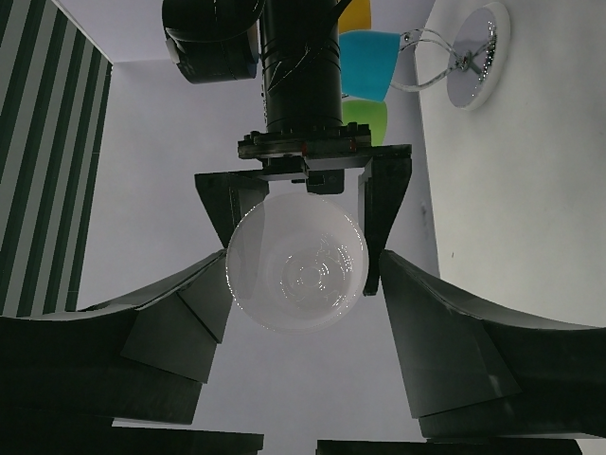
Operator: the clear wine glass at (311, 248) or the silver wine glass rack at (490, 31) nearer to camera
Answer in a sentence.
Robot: Between the clear wine glass at (311, 248) and the silver wine glass rack at (490, 31), the one that comes first in depth is the clear wine glass.
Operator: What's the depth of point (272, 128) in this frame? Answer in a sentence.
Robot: The camera sees point (272, 128) at a depth of 0.184 metres.
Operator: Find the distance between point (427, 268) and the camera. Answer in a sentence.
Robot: Point (427, 268) appears at a camera distance of 0.667 metres.
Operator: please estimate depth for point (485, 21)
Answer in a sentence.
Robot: The scene depth at point (485, 21) is 0.402 metres.
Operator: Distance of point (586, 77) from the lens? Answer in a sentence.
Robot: Point (586, 77) appears at a camera distance of 0.278 metres.
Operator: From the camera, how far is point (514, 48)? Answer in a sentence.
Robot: Point (514, 48) appears at a camera distance of 0.376 metres.
